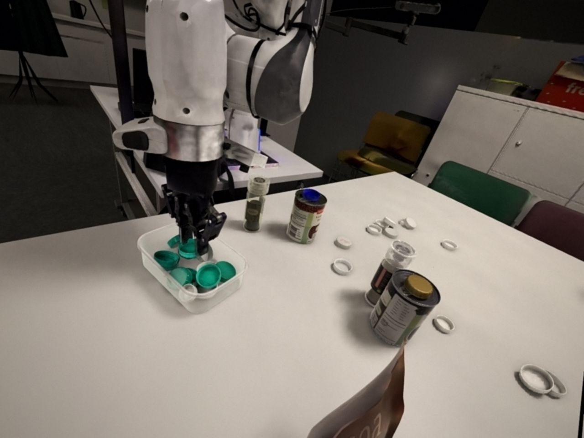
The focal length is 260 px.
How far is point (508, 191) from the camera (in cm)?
139.8
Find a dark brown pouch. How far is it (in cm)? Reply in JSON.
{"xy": [358, 411], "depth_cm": 15.1}
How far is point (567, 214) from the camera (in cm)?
120.9
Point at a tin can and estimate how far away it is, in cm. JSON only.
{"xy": [307, 213], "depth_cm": 57.1}
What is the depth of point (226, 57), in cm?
30.3
